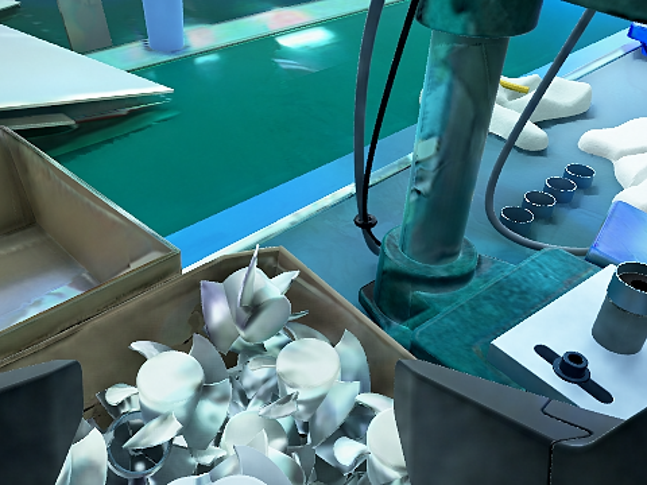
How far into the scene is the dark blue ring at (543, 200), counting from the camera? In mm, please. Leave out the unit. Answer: 459
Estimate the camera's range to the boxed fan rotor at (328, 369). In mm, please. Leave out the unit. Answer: 216
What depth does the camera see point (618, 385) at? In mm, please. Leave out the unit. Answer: 251
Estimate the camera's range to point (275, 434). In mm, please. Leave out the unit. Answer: 215
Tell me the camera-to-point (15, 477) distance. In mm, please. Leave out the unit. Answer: 80
